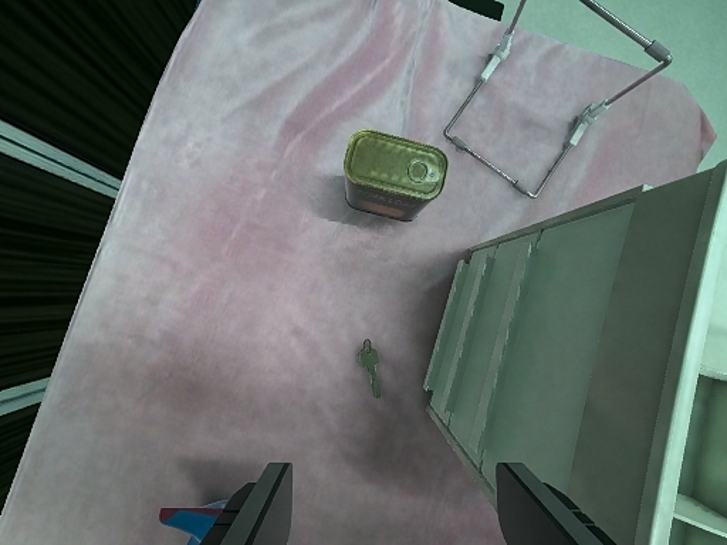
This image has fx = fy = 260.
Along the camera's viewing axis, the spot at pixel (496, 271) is 264 millimetres out.
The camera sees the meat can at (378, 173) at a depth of 248 millimetres.
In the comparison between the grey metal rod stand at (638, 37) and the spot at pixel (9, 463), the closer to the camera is the grey metal rod stand at (638, 37).
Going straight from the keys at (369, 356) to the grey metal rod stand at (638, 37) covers 408 millimetres.
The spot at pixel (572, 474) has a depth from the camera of 127 millimetres.
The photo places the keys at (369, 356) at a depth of 307 millimetres.
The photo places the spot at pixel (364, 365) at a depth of 305 millimetres.
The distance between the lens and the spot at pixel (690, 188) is 118 millimetres.
